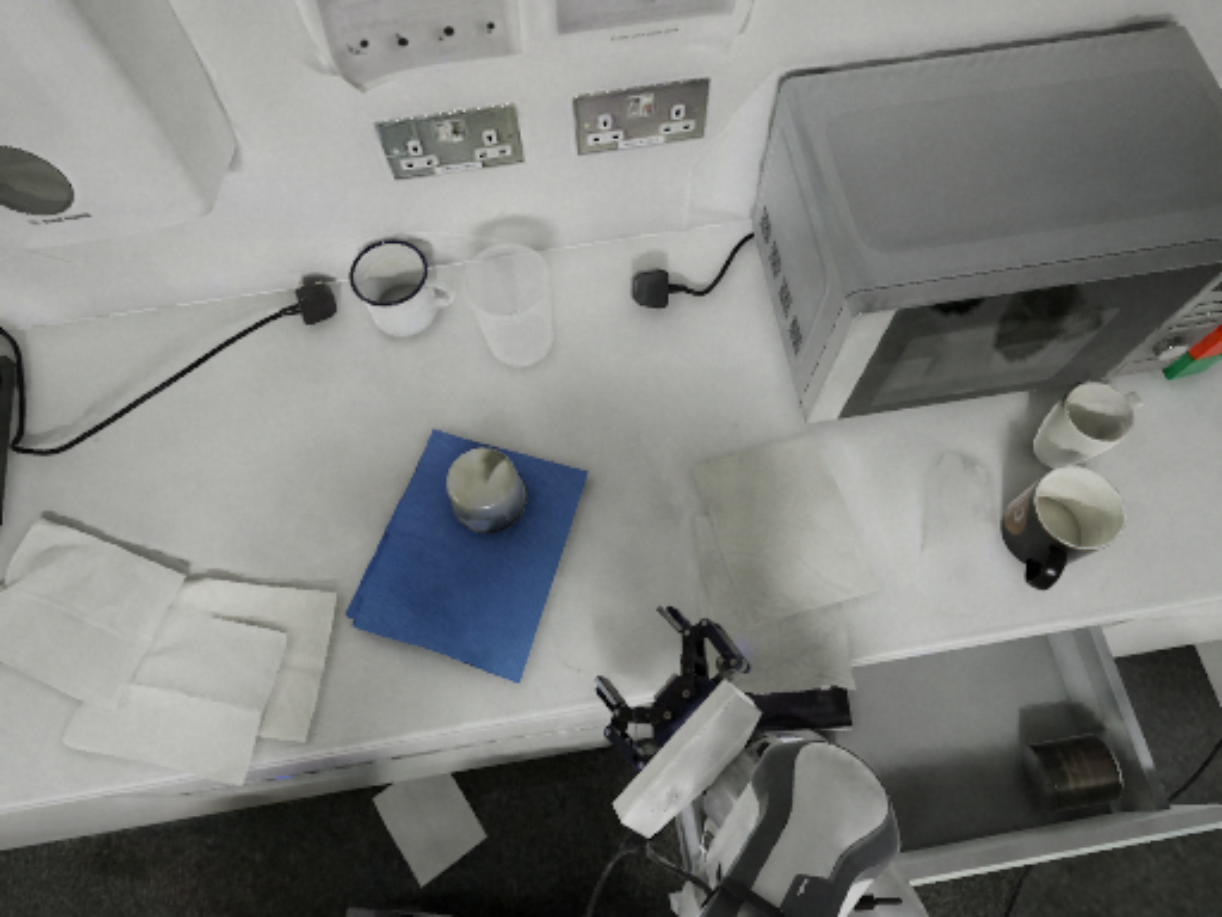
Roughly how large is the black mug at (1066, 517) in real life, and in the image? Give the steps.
Real size ≈ 12.2 cm
Opposite edges: (1013, 556), (1111, 484)
Size in the image = √((1111 - 1013)² + (556 - 484)²) = 122 px
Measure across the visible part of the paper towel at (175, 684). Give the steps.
Real size ≈ 15.3 cm
Opposite edges: (158, 763), (192, 614)
Size in the image = √((192 - 158)² + (763 - 614)²) = 153 px
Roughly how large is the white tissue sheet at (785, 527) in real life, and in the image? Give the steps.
Real size ≈ 19.5 cm
Opposite edges: (757, 446), (813, 608)
Size in the image = √((813 - 757)² + (608 - 446)²) = 171 px
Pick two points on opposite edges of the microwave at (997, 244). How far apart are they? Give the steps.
Real size ≈ 36.3 cm
Opposite edges: (972, 52), (1017, 391)
Size in the image = √((1017 - 972)² + (391 - 52)²) = 342 px
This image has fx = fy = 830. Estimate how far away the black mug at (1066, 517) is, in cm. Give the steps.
Distance = focal length · real size / size in the image = 830 · 12.2 / 122 = 83.0 cm
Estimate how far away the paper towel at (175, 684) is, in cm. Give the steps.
Distance = focal length · real size / size in the image = 830 · 15.3 / 153 = 83.0 cm
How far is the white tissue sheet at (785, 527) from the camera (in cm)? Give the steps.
Distance = focal length · real size / size in the image = 830 · 19.5 / 171 = 94.6 cm
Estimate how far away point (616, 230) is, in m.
1.069
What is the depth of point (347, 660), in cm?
89.0
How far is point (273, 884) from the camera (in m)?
1.615
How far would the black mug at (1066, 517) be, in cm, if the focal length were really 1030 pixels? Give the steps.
Distance = focal length · real size / size in the image = 1030 · 12.2 / 122 = 103.0 cm
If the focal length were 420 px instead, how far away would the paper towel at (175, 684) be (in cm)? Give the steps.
Distance = focal length · real size / size in the image = 420 · 15.3 / 153 = 42.0 cm
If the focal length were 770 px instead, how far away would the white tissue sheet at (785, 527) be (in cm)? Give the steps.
Distance = focal length · real size / size in the image = 770 · 19.5 / 171 = 87.8 cm
